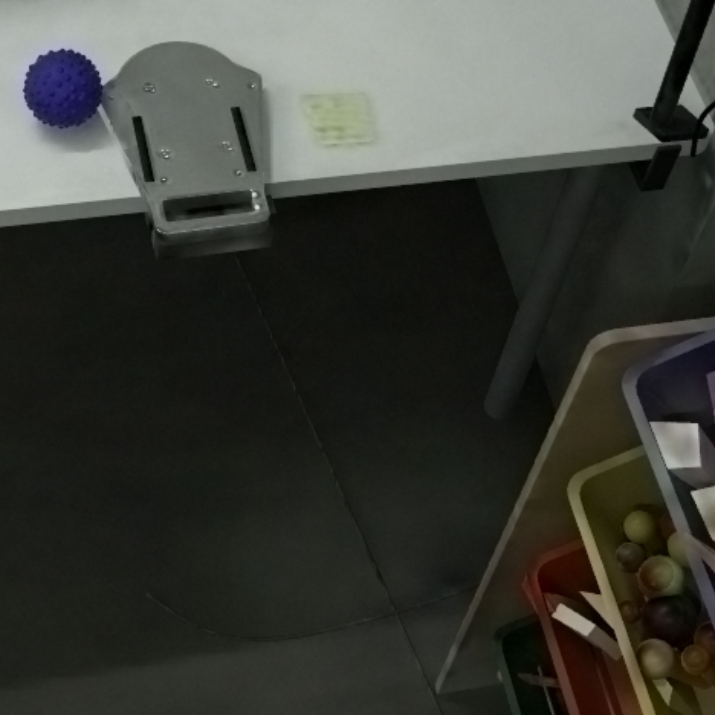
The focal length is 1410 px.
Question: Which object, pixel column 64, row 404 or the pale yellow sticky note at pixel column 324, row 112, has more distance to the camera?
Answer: pixel column 64, row 404

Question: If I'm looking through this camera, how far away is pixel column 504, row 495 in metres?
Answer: about 2.21 m

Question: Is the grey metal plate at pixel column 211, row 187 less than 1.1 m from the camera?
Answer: no

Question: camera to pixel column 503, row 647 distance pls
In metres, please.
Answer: about 1.82 m

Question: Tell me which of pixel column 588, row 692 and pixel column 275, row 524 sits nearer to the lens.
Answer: pixel column 588, row 692

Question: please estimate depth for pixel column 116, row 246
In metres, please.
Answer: about 2.39 m

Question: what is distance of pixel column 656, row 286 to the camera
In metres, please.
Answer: about 1.89 m

